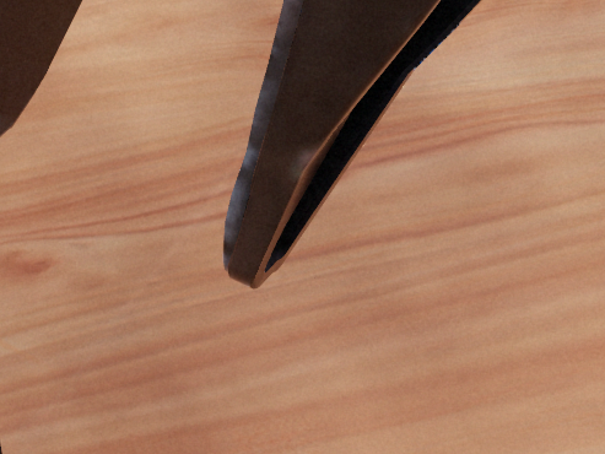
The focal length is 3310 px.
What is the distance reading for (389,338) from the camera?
2.119ft

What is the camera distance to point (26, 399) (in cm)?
62.1

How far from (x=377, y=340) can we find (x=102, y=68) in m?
0.103

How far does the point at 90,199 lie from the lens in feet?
2.203

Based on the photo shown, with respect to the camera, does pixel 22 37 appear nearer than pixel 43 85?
Yes

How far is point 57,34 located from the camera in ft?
1.735

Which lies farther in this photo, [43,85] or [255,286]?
[43,85]

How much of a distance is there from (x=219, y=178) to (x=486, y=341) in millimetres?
71

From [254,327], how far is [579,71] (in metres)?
0.120

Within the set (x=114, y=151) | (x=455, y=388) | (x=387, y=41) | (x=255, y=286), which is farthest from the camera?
(x=114, y=151)

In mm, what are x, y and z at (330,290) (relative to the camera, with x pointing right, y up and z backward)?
(6, -13, -656)

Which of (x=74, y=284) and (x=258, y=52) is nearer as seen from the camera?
(x=74, y=284)

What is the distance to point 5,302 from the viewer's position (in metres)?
0.643

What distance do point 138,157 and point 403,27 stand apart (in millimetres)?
223

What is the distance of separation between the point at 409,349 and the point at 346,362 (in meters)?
0.014

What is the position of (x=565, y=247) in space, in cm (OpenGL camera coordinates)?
(5.4, -0.4, -67.5)

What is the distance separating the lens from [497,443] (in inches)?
24.57

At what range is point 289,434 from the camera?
0.620 m

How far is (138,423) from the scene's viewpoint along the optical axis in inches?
24.34

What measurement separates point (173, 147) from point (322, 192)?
0.181 m

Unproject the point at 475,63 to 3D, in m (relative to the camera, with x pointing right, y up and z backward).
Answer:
(0.038, 0.036, -0.724)

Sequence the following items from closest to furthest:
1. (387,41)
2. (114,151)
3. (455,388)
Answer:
(387,41) < (455,388) < (114,151)

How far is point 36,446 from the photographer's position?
2.003 feet
